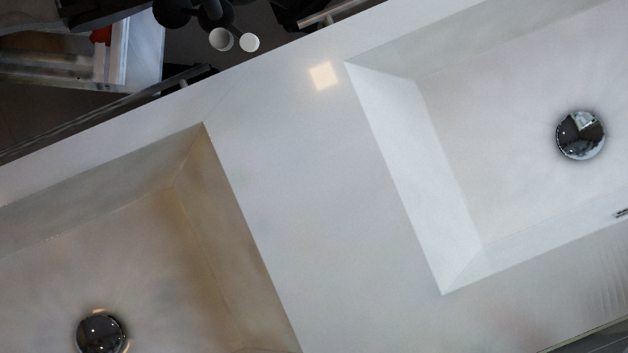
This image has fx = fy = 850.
Prompt: which of the surface at (358, 11) and the surface at (378, 169) does the camera see from farther away
Reply in plain English.
Response: Out of the surface at (358, 11) and the surface at (378, 169), the one further from the camera is the surface at (358, 11).

Prompt: From the viewpoint of this shot, is the surface at (548, 328) under 55 cm away?
Response: No

Prompt: What is the depth value of the surface at (465, 24)? Reply in plain English.
Response: The surface at (465, 24) lies at roughly 111.2 cm from the camera.

